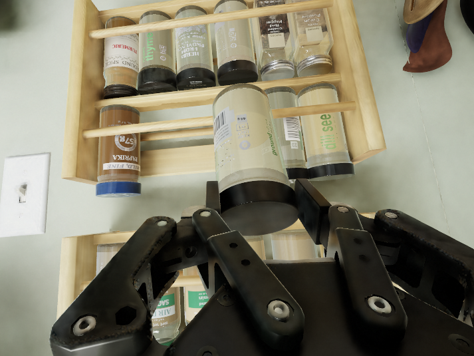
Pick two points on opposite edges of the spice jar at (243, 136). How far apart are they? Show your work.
True size ≈ 4.5 cm
Opposite edges: (214, 139), (277, 134)
Size in pixels = √((277 - 214)² + (139 - 134)²) = 63 px
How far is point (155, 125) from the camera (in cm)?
28.6
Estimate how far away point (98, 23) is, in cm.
35.3
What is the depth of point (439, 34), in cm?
35.7
